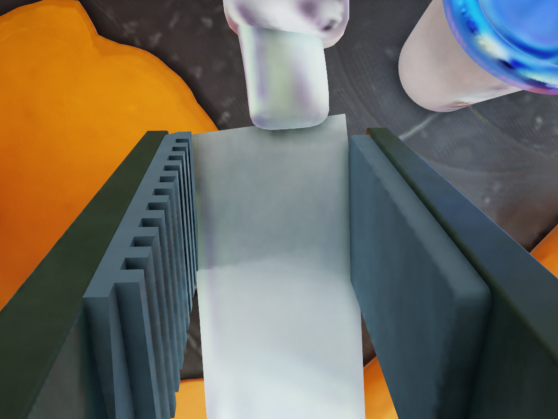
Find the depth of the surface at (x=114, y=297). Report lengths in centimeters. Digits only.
4.0

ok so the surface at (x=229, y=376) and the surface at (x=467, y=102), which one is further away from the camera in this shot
surface at (x=467, y=102)

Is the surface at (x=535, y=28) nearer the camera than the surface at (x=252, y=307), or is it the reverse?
surface at (x=252, y=307)

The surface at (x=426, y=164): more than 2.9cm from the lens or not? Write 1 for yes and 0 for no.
1

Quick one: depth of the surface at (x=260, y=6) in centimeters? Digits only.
7.5

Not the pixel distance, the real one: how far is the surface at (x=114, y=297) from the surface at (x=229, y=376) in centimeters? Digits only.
5.1

